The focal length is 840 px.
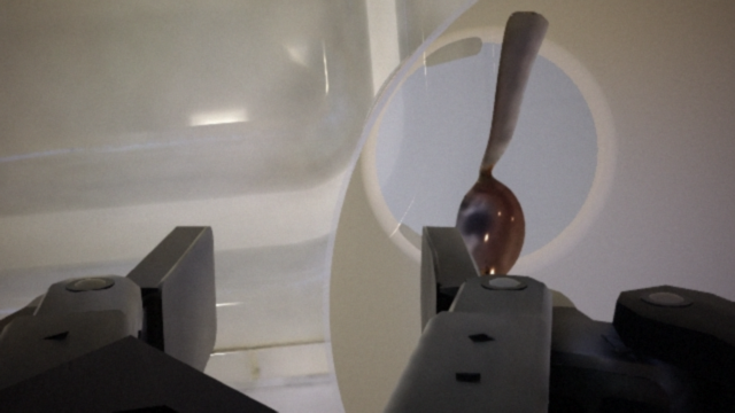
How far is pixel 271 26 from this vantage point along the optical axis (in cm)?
53.6

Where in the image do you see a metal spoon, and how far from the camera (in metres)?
(494, 249), 0.359 metres

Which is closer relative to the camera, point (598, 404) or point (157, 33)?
point (598, 404)

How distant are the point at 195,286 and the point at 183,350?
1.3cm

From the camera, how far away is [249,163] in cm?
54.1

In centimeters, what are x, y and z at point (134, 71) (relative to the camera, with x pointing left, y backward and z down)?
(14.9, -54.1, -8.6)

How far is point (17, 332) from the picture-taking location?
7.6 cm

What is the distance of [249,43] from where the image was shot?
0.538m

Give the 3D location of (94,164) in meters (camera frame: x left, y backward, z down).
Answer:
(0.176, -0.545, -0.027)

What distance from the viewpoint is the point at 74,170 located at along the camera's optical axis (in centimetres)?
54.4

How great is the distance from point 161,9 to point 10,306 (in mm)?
238

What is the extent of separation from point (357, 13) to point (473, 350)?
0.468 metres

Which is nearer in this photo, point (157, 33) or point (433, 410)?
point (433, 410)

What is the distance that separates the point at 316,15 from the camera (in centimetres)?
53.4

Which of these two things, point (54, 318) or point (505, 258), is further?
point (505, 258)

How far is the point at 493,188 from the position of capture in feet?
1.127

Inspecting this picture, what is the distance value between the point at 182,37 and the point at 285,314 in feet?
0.799

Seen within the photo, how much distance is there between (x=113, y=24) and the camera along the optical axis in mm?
536
